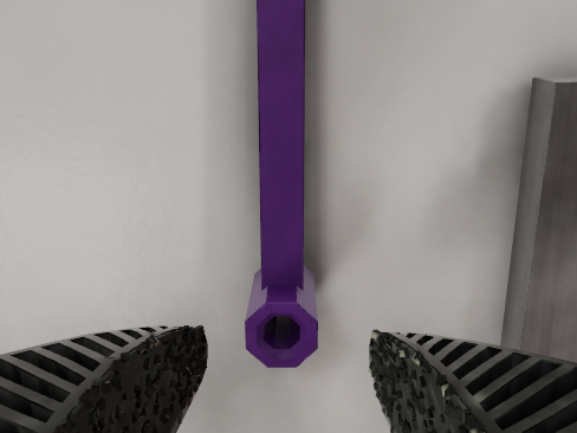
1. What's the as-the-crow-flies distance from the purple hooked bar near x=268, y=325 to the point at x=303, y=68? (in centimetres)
I'd say 4.8 centimetres.
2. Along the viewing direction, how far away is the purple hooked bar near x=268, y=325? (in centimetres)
It's 10.1 centimetres away.
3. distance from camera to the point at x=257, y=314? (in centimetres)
Depth: 9.2 centimetres.
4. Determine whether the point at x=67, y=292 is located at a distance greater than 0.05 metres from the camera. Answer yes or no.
yes
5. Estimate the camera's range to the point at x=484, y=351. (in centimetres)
The camera is 6.9 centimetres from the point at x=484, y=351.
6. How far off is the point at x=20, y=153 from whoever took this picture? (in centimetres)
Its depth is about 10.8 centimetres.
